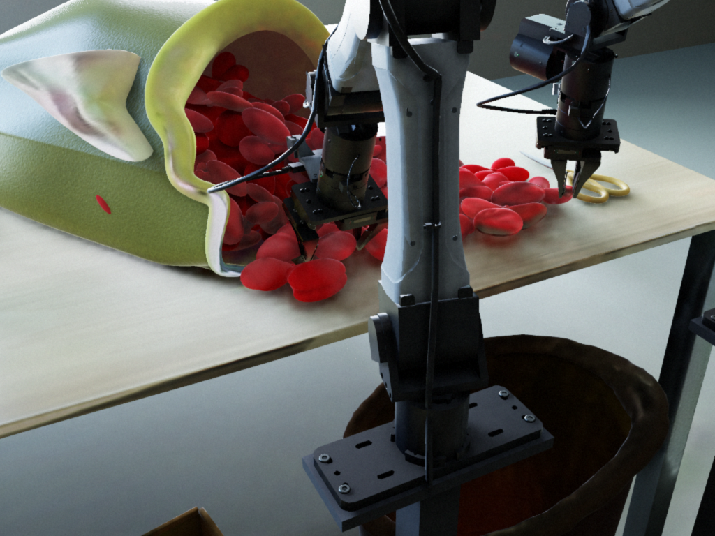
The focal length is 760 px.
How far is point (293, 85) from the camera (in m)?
1.25
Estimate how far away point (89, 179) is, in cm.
98.6
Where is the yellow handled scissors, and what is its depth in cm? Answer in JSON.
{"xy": [594, 187], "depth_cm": 115.5}
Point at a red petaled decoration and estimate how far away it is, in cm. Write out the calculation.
Position in the image: (264, 139)
Endpoints: (263, 164), (267, 111)
Size in the image = sqrt((267 - 263)^2 + (164 - 111)^2) = 53 px
Real size ≈ 7.4 cm
Depth = focal length * real size / size in the image = 760 * 7.4 / 53 = 106.1 cm
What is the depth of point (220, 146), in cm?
106.7
